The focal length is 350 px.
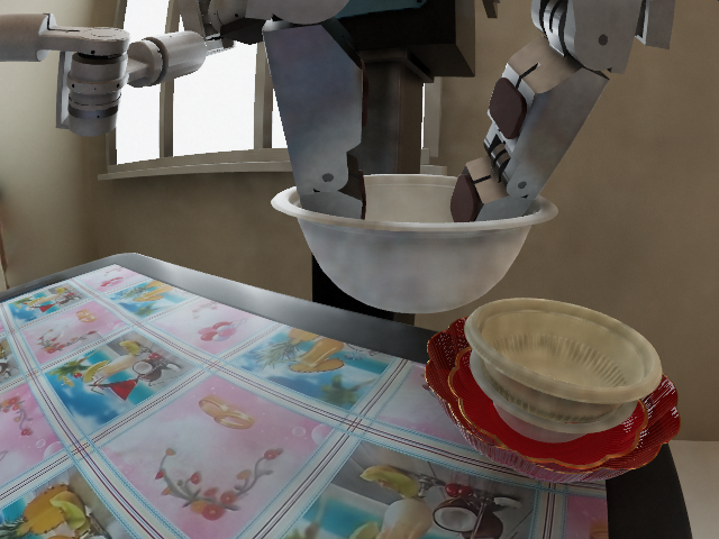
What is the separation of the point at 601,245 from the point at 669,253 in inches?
9.76

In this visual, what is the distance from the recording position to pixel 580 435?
0.576ft

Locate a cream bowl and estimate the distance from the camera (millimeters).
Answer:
(599, 366), 225 millimeters

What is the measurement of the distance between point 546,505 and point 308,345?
25.8 cm

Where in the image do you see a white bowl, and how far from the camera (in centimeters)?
(396,273), 13.8 centimeters

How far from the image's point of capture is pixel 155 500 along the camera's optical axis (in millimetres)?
148

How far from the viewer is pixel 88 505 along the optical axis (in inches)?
5.03

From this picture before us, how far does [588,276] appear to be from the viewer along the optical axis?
904 millimetres

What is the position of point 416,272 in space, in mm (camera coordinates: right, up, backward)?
(22, -1, -136)

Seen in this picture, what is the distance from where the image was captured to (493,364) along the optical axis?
0.180 meters

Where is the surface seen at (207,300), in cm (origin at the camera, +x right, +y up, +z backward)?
(-20.5, -4.2, -43.4)

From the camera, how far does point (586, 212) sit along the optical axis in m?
0.859

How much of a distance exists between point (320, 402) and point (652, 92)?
1.160m

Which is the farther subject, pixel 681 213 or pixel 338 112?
pixel 681 213

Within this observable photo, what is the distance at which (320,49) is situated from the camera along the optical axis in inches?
3.75

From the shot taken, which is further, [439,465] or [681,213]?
[681,213]

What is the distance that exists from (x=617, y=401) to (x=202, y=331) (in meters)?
0.376

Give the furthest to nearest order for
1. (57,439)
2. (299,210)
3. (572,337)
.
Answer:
(572,337)
(57,439)
(299,210)

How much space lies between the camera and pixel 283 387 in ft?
0.892
